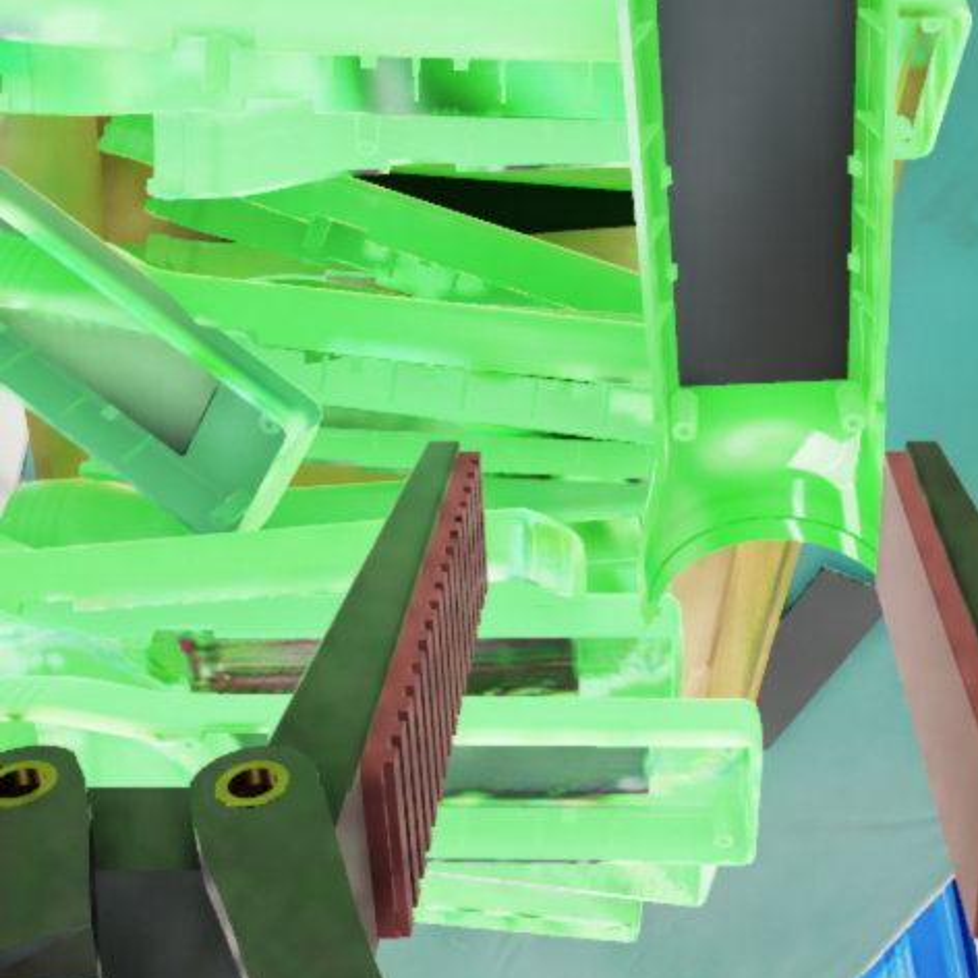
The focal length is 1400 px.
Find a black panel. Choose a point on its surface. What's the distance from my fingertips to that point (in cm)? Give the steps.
Where the fingertips would meet: at (681, 512), depth ≈ 19.8 cm
Black panel: at (778, 191), depth ≈ 23.5 cm
Forward = object depth − fingertip depth = 23.5 − 19.8 = 3.7 cm
Right of the fingertips ≈ 1.7 cm
Down from the fingertips ≈ -5.1 cm
Straight-line distance = √(forward² + right² + down²) = √(3.7² + 1.7² + (-5.1)²) = 6.5 cm
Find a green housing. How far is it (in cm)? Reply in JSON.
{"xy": [666, 751], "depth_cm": 31.6}
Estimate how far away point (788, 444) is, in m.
0.277
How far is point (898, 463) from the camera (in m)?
0.188
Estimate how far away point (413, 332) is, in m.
0.295
